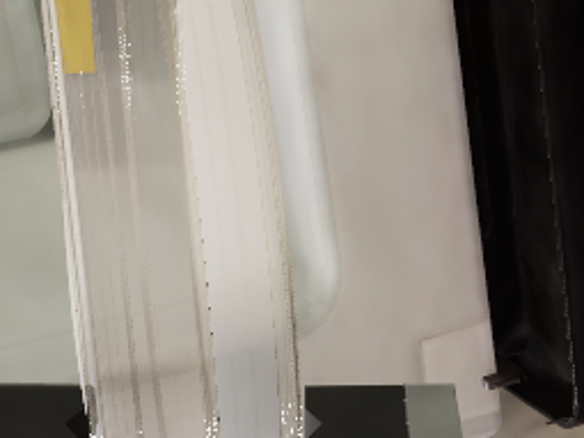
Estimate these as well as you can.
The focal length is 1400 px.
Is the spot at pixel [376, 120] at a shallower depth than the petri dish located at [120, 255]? no
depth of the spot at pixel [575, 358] approx. 26.9 cm
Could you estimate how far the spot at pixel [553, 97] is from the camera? approx. 25.8 cm
